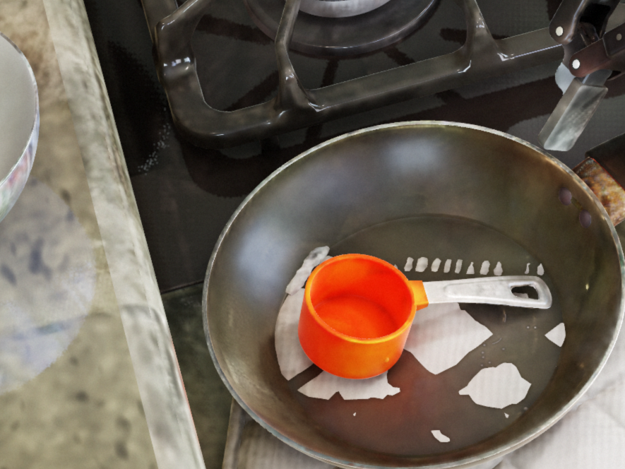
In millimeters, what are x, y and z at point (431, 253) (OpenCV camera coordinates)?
(59, 9, 1126)

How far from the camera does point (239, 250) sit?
111.1cm

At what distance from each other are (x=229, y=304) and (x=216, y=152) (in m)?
0.119

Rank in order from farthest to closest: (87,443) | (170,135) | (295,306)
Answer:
(170,135)
(295,306)
(87,443)

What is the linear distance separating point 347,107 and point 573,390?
20.8cm

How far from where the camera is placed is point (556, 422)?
1062mm

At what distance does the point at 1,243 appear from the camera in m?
0.965

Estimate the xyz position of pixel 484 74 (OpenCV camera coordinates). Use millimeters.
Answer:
(88, -82, 1169)

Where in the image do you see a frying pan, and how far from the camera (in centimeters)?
[491, 176], 112.8 centimeters

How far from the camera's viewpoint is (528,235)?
1121 millimetres

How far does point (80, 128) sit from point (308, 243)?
17.7 centimetres

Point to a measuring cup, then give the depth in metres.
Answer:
(366, 299), 1.107 metres

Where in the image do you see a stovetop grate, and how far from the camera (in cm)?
[200, 119], 116.9 cm

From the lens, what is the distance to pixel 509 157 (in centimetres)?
112.0

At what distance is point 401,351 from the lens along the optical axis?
1.084 meters

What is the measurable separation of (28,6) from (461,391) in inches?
10.71

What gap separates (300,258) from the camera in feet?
3.711

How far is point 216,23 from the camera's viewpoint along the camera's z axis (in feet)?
4.079

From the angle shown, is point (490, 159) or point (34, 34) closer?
point (34, 34)
